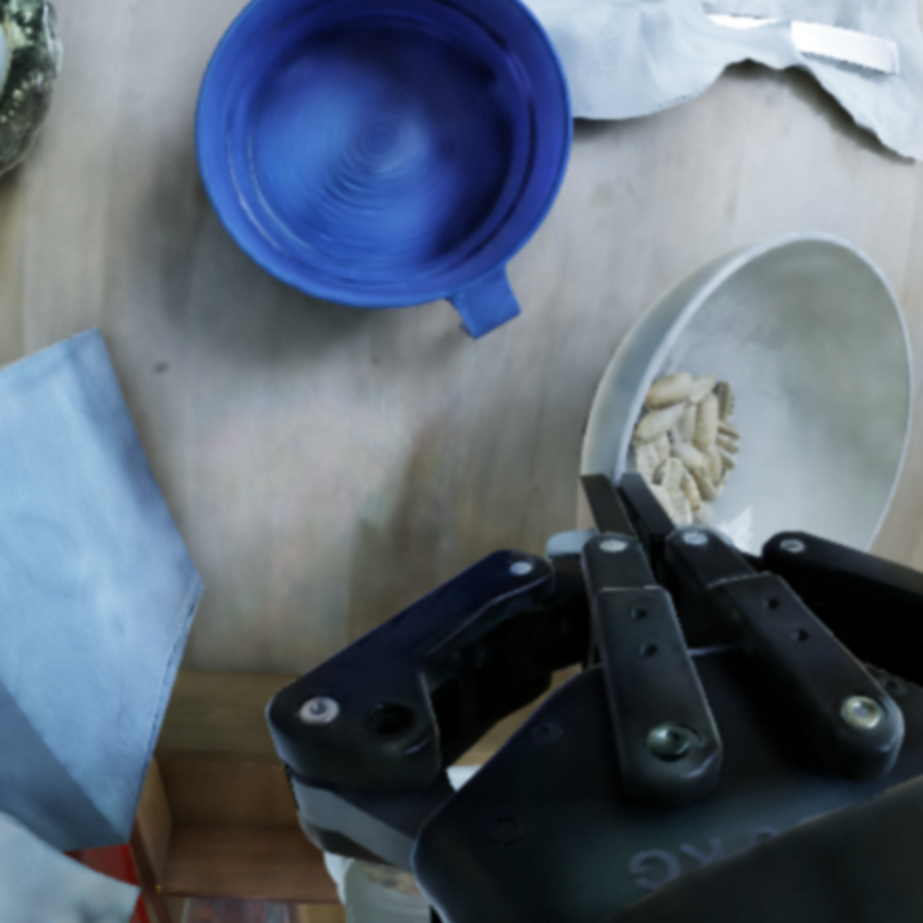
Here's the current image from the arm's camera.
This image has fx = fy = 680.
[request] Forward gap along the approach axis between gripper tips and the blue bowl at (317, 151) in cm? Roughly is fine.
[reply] 7
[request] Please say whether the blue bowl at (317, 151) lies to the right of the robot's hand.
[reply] no
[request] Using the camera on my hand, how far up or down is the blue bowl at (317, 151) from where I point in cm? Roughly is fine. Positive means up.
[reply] +10
